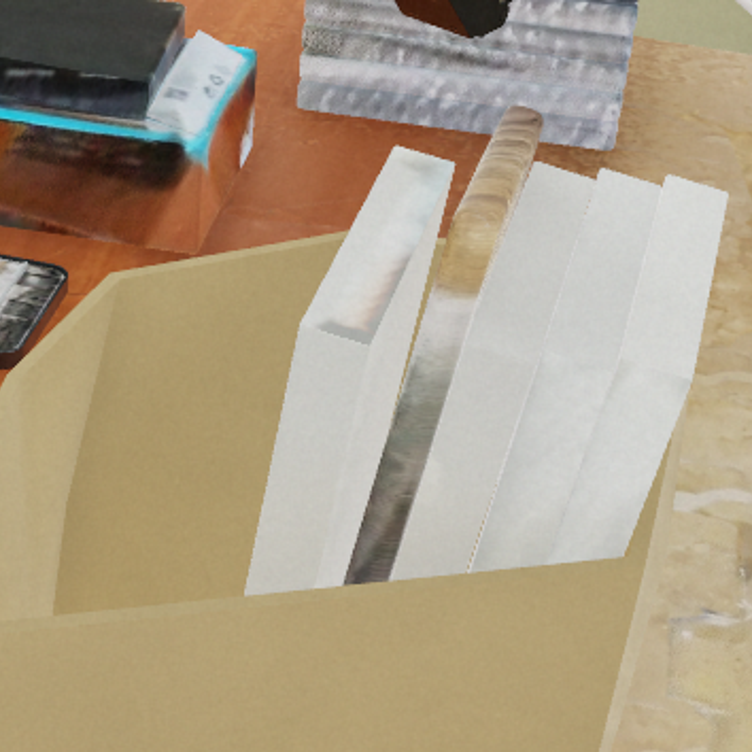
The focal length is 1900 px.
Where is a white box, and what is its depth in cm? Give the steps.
Location: (510, 313)
Endpoints: (456, 367), (527, 390)
Size in the image = sqrt((527 - 456)^2 + (390 - 367)^2) = 75 px
Real size ≈ 1.5 cm
Distance from the camera = focal length * real size / size in the image = 1900 * 1.5 / 75 = 38.0 cm
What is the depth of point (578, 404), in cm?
38.6
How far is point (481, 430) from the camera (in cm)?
39.3
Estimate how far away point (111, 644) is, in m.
0.366
